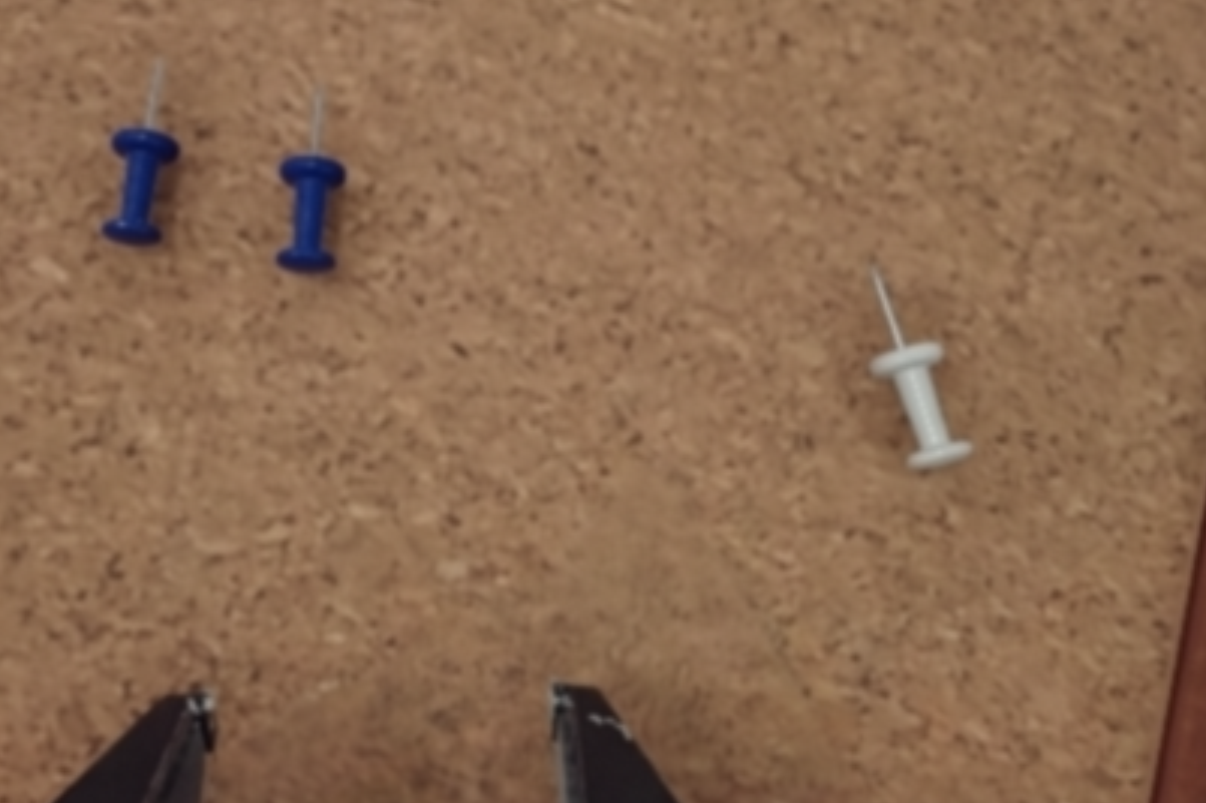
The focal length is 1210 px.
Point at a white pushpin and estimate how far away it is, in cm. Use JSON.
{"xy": [927, 410], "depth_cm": 13.1}
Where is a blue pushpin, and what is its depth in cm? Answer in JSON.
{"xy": [320, 178], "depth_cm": 14.0}
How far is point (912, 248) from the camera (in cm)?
14.3
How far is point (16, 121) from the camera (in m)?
0.148
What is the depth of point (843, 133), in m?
0.149
